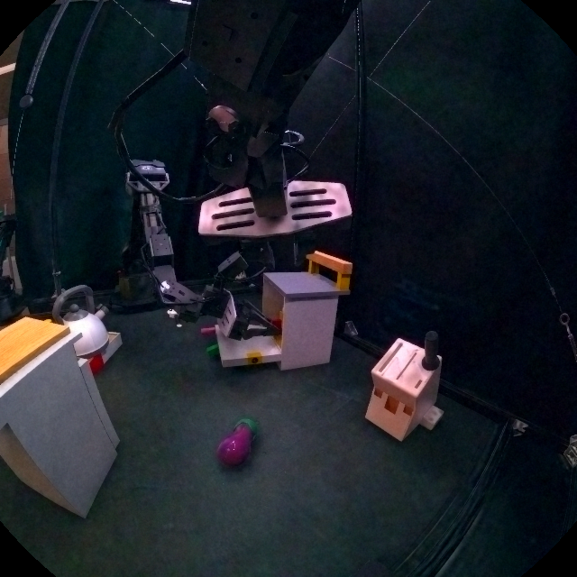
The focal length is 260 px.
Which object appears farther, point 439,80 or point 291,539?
point 439,80

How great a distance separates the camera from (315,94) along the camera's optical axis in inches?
23.02

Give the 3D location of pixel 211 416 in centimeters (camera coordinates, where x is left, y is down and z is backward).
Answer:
(11.4, 18.8, -33.2)

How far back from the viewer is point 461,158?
331 mm

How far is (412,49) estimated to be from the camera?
32.5 centimetres

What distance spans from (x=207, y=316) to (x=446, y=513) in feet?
2.228

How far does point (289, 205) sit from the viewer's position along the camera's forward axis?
0.236 meters

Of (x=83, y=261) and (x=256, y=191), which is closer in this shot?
(x=256, y=191)

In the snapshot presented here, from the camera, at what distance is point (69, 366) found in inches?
6.77

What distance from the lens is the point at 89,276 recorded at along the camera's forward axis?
2.389ft

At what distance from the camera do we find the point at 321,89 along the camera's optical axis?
564mm

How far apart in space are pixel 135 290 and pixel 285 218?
2.087 feet

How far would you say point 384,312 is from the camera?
52.0cm

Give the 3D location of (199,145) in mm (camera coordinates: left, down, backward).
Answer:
(337, -542, -824)

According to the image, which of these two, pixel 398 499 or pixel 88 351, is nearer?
pixel 398 499

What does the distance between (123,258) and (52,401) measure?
0.626 metres

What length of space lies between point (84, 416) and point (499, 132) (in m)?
0.682
